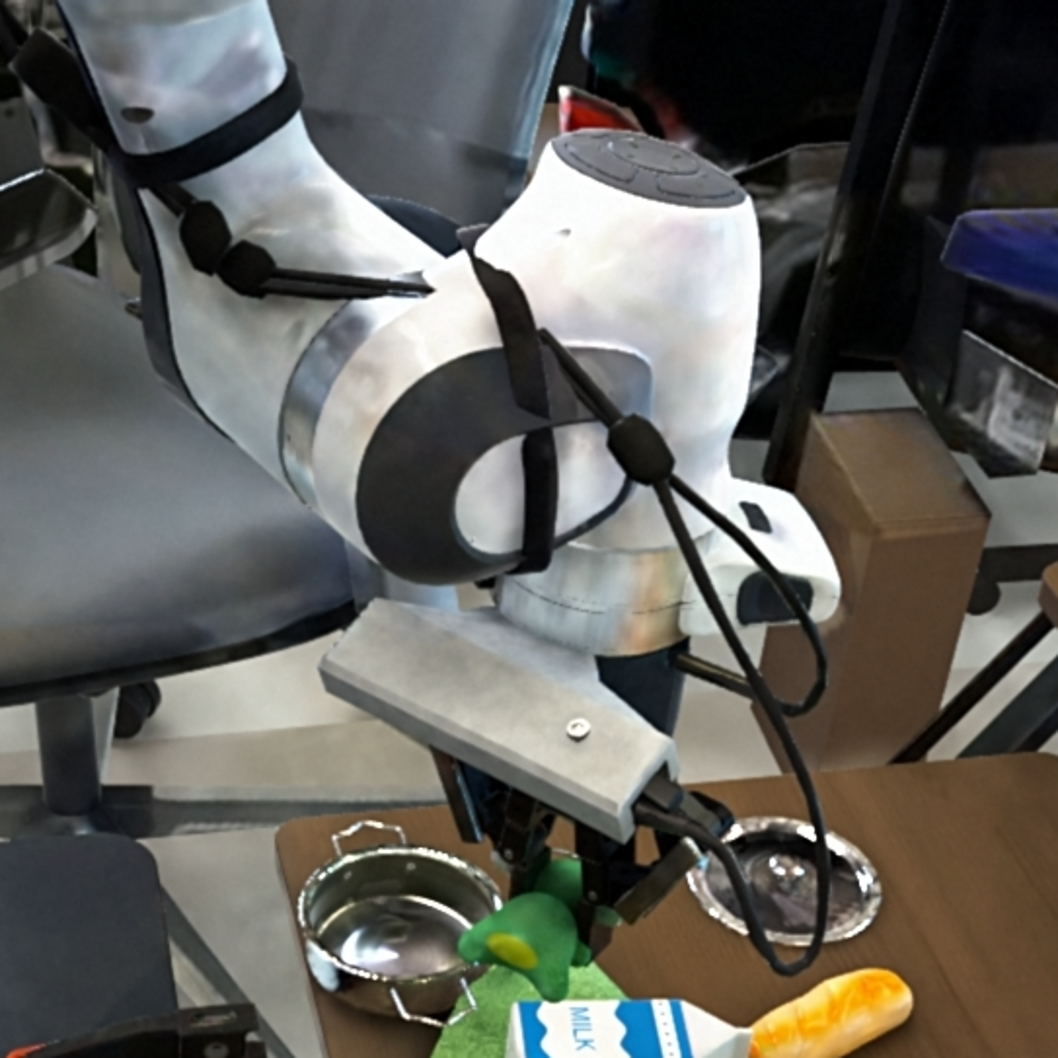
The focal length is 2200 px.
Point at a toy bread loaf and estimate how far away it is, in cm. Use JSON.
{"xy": [854, 1002], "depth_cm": 102.6}
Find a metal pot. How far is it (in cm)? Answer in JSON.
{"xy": [388, 932], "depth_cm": 106.7}
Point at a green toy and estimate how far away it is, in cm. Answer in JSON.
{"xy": [538, 920], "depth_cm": 92.0}
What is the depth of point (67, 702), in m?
1.863
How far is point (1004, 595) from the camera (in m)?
2.689
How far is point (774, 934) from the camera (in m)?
1.089
